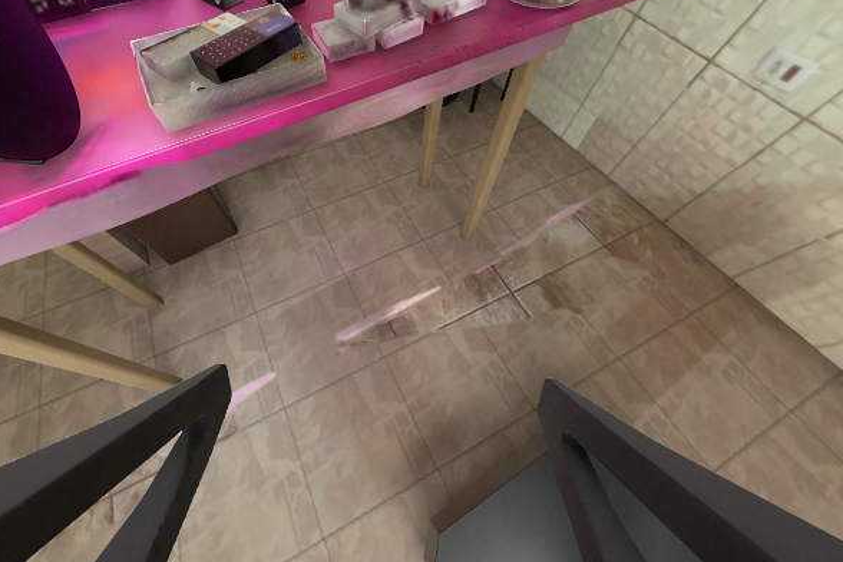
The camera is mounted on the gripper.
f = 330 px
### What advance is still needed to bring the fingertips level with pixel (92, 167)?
around 24.3 cm

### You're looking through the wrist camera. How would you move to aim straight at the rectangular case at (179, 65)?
left 22.6 cm, up 12.6 cm

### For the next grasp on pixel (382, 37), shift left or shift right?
left

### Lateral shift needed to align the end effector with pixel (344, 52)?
left 5.9 cm

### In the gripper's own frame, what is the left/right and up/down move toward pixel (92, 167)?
left 29.2 cm, up 3.1 cm

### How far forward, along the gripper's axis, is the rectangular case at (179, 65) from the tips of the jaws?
around 31.6 cm

